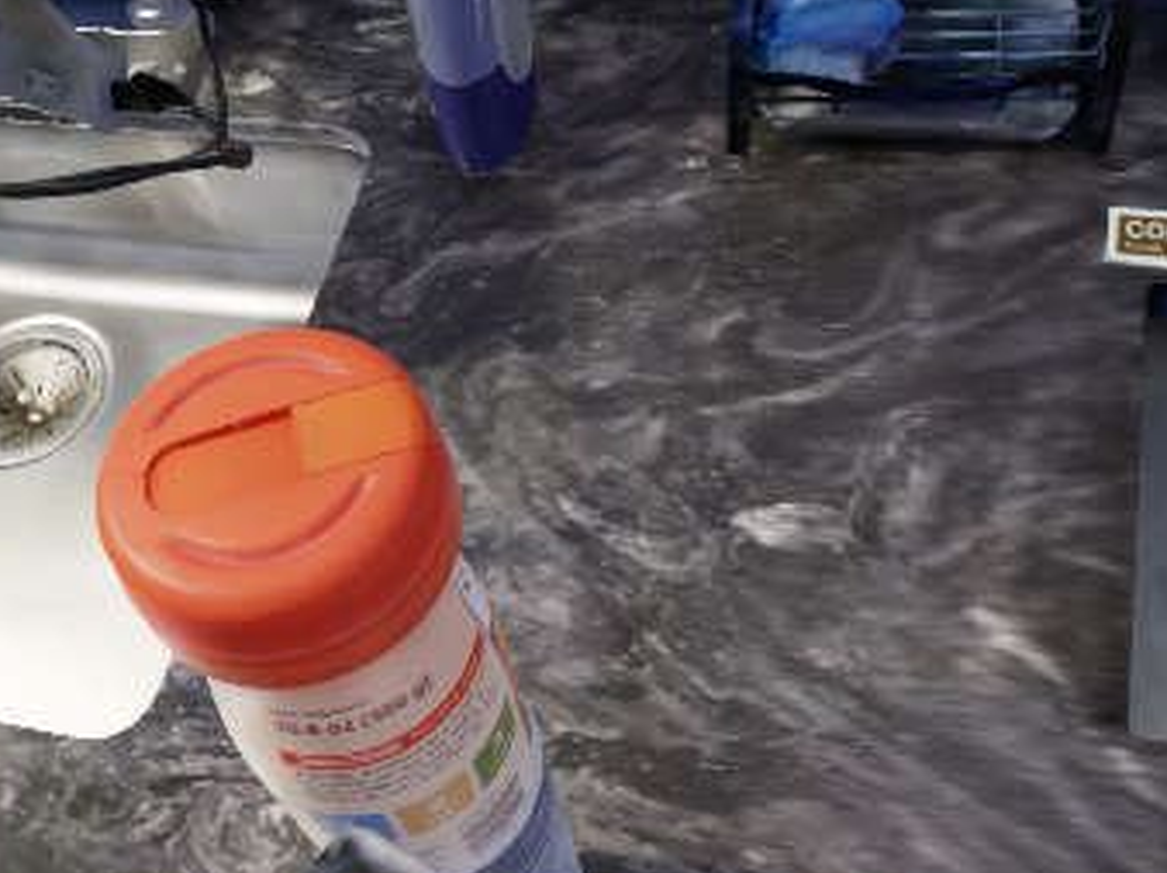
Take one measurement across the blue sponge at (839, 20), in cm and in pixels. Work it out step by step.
Physical size ≈ 6.8 cm
Edges: (760, 14), (900, 25)
Apparent size = √((900 − 760)² + (25 − 14)²) = 140 px
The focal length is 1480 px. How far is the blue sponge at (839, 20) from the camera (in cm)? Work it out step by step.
Distance = focal length × physical size / apparent size = 1480 × 6.8 / 140 = 71.9 cm
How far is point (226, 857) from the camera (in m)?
0.631
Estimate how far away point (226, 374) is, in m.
0.315
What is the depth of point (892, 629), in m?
0.635
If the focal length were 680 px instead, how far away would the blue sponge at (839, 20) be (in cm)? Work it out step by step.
Distance = focal length × physical size / apparent size = 680 × 6.8 / 140 = 33.0 cm
